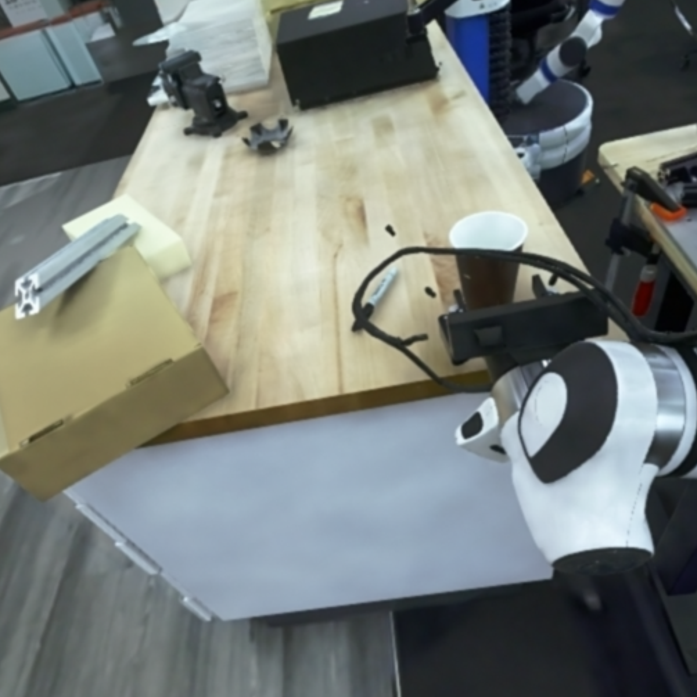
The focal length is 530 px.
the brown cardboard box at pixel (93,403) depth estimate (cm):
59
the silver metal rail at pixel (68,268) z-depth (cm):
76
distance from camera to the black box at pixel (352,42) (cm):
119
